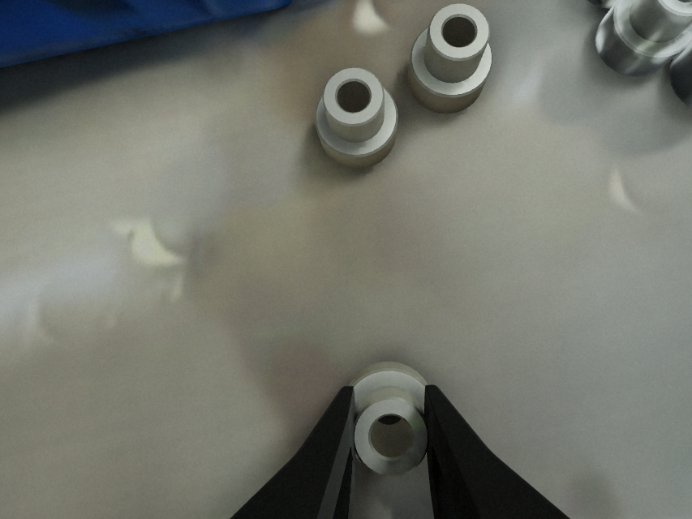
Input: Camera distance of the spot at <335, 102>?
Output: ~0.122 meters
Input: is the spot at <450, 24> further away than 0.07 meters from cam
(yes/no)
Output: yes
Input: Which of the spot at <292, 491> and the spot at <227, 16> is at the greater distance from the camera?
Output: the spot at <227, 16>
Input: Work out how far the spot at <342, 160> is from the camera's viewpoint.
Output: ~0.140 meters
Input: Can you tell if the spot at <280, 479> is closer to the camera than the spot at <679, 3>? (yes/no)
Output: yes
